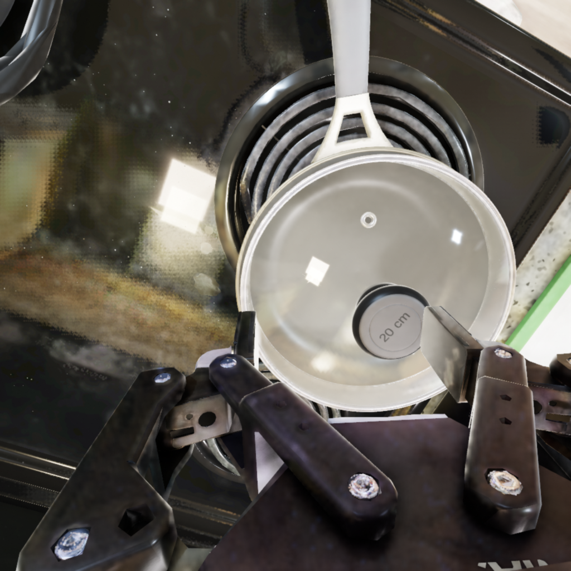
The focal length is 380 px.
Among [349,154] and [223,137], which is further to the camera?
[223,137]

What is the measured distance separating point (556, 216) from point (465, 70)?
19.8cm

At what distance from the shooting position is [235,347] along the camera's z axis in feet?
0.437

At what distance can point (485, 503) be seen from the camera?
6.6 cm

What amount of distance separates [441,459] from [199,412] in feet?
0.209

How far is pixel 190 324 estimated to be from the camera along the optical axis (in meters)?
0.371

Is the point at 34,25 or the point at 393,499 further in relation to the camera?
the point at 34,25

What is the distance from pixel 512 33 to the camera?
0.291m

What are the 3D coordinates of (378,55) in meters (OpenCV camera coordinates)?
(0.073, -0.180, 0.300)

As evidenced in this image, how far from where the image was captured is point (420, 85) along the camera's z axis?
304mm

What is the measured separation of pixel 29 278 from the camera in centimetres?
35.0

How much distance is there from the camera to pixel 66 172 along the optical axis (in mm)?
320

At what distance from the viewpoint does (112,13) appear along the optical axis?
0.284 meters

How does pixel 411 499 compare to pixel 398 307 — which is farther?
pixel 398 307

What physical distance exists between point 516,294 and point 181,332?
1.211 feet

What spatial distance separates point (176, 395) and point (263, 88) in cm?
27.4

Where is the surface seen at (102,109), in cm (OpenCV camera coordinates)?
(-14.6, -14.0, 30.5)
